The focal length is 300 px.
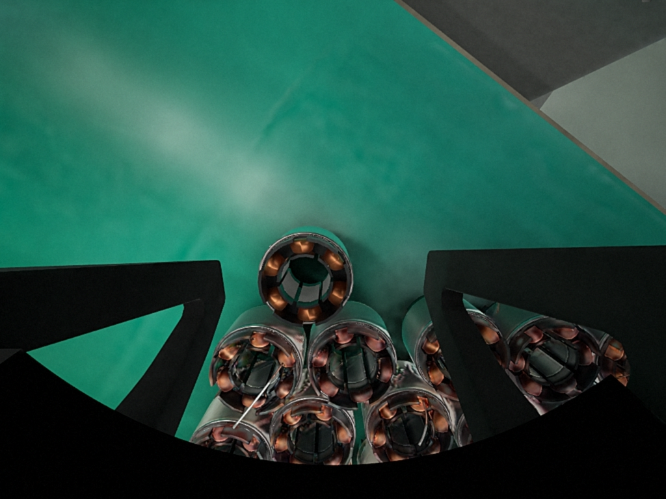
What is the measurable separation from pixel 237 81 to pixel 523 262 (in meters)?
0.16

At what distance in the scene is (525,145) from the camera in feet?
0.53

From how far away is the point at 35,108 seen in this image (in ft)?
0.51

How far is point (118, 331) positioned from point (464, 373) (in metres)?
0.19

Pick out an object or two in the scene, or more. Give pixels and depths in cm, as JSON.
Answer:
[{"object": "copper wound stator", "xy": [330, 251], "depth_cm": 13.3}]

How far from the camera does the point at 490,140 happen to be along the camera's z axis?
0.528ft

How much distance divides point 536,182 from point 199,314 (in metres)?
0.18

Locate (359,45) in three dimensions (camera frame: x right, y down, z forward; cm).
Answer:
(1.3, -10.4, 15.2)

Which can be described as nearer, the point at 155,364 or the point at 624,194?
the point at 155,364

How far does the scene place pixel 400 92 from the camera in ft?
0.51

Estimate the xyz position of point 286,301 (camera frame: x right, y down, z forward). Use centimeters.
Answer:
(-2.1, 2.4, 13.8)

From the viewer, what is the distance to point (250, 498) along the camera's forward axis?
0.051ft

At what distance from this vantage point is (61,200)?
164 millimetres

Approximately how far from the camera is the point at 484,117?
0.521ft

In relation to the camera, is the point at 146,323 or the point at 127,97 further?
the point at 146,323

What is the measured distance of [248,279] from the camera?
17.3cm

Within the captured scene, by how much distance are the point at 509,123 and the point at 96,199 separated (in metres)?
0.23

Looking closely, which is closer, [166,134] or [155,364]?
[155,364]
